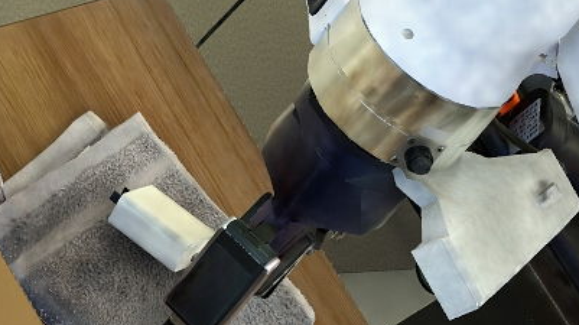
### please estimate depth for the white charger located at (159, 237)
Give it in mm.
1035

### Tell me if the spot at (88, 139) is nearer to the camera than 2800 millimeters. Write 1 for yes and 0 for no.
1

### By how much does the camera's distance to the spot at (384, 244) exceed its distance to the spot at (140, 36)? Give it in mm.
1379

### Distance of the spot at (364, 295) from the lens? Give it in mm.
2493

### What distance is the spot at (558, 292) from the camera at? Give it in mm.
1252

